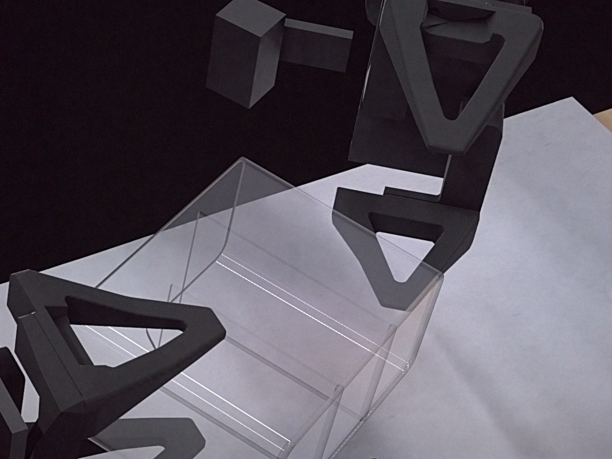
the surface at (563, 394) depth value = 923 mm
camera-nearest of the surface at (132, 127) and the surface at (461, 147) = The surface at (461, 147)
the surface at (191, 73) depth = 1993 mm
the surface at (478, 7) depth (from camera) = 735 mm
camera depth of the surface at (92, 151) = 2018 mm
